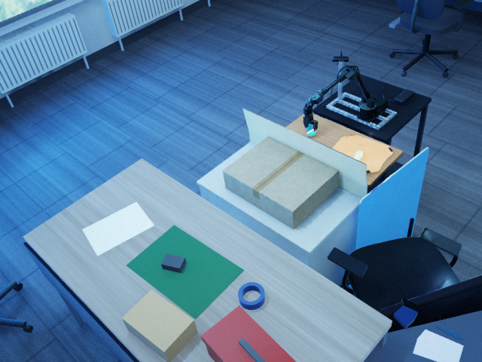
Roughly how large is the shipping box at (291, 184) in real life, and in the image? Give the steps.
Actual span ~ 52.5 cm
Edges: (242, 155), (322, 203)
Apparent span = sqrt((322 - 242)**2 + (203 - 155)**2) = 93 px
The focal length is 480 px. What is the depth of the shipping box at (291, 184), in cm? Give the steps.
Depth = focal length * actual span / apparent span = 480 * 52.5 / 93 = 271.0 cm
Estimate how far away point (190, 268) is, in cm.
212.0
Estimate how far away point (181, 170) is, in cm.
389.9
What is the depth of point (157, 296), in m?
1.925
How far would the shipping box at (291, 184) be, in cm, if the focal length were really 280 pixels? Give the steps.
Depth = focal length * actual span / apparent span = 280 * 52.5 / 93 = 158.1 cm
